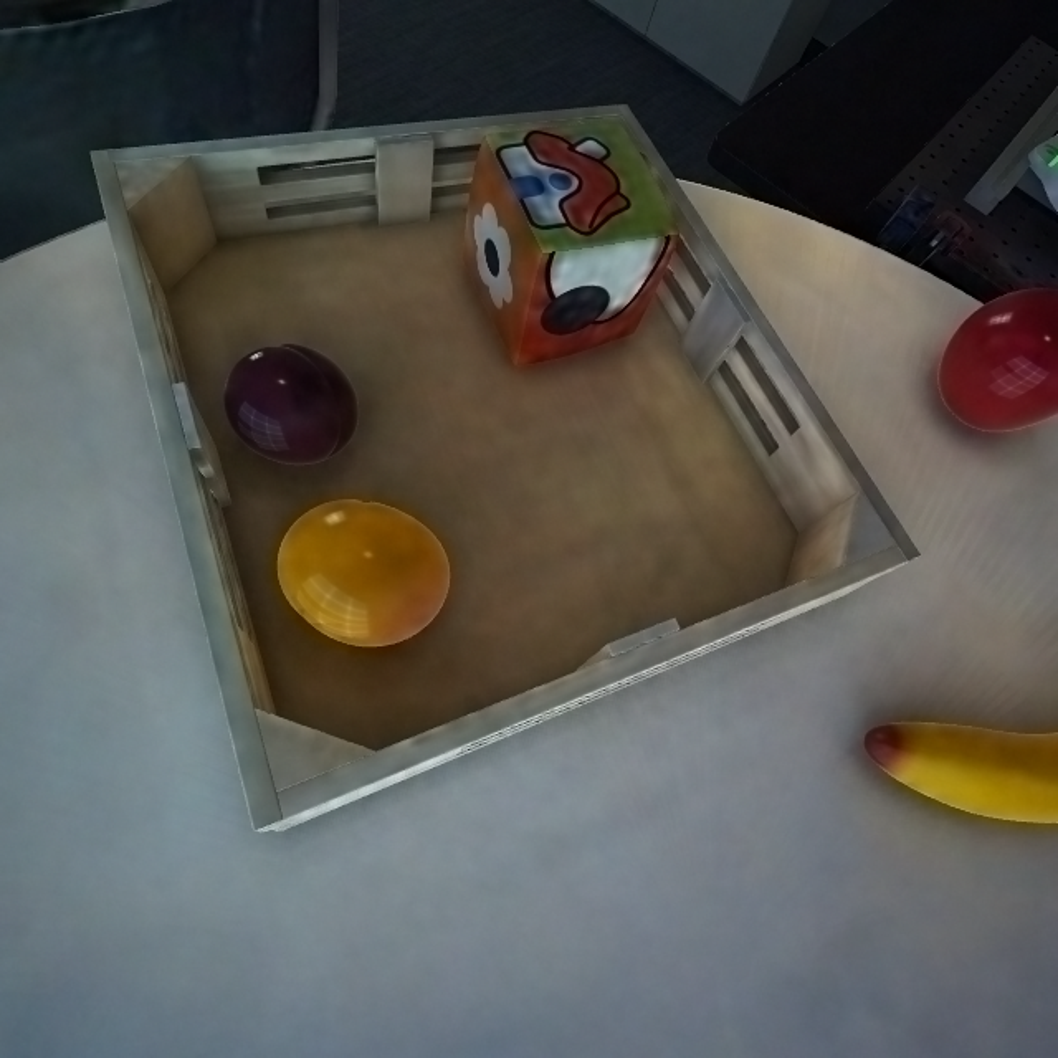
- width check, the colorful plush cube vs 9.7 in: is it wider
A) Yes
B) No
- B
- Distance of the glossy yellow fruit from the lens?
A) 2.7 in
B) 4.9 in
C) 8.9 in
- C
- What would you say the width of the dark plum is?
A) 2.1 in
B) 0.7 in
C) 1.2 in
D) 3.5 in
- A
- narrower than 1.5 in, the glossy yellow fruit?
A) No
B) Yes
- A
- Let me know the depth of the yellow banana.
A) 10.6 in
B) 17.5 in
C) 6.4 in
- A
